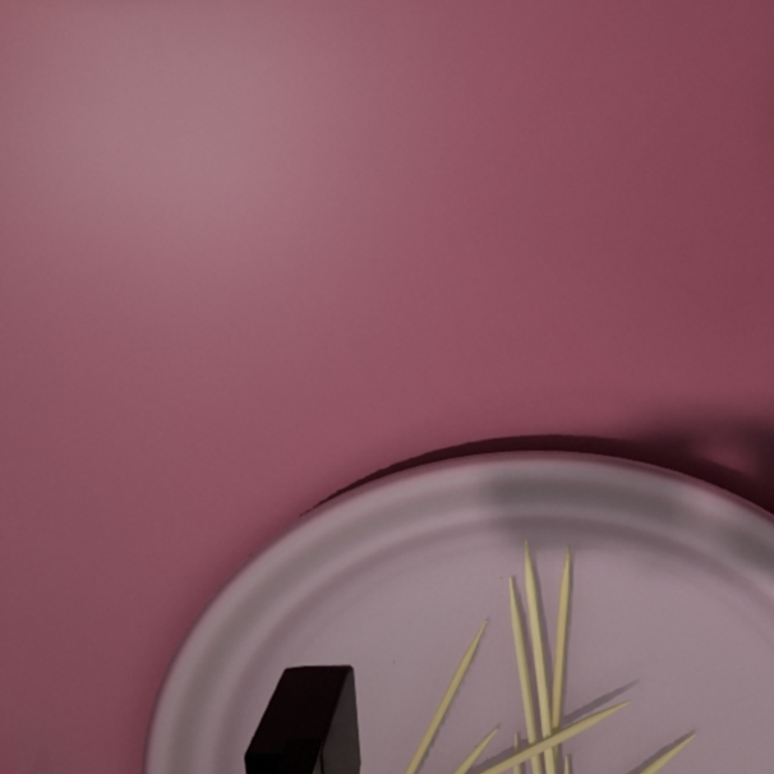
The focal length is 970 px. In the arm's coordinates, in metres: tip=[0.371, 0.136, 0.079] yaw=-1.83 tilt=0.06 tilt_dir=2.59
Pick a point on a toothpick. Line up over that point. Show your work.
Toothpick: pixel (540, 659)
Going straight down, the gripper lands at: (569, 518)
Offset right in the image ≈ -0.005 m
Offset up in the image ≈ -0.029 m
Image right, in the arm's axes = (cos(yaw), sin(yaw)) = (cos(-1.83), sin(-1.83)) = (-0.256, -0.967)
Image up, in the arm's axes = (-sin(yaw), cos(yaw)) = (0.967, -0.256)
Move = offset right · image right + offset up · image up = -0.005 · (-0.256, -0.967) + (-0.029) · (0.967, -0.256) = (-0.027, 0.012) m
Target = tip + move = (0.371, 0.136) + (-0.027, 0.012) = (0.344, 0.148) m
Distance to move = √((-0.027)² + 0.012²) = 0.030 m
Lined up before the move (within 0.02 m)? 0.030 ≥ 0.02, so no
